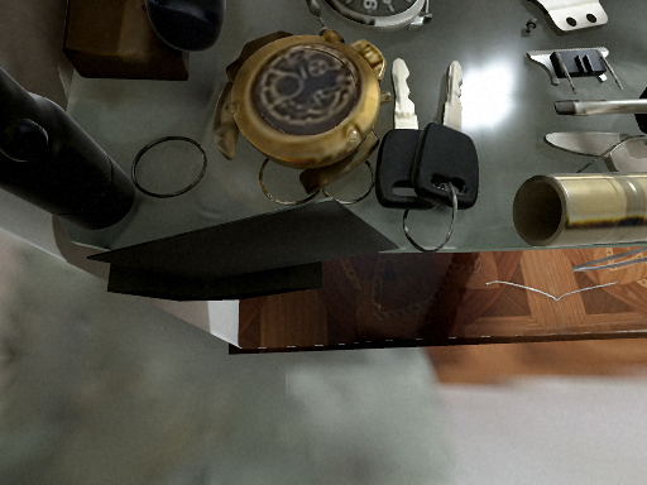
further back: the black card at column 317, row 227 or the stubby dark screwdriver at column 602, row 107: the stubby dark screwdriver
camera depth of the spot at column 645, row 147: 0.140 metres
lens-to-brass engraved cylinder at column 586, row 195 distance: 0.102 metres
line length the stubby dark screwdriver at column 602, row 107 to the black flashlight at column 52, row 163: 0.176 metres
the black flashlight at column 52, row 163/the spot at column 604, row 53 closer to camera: the black flashlight at column 52, row 163
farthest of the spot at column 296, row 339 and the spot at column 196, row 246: the spot at column 296, row 339
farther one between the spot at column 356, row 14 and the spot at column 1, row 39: the spot at column 356, row 14
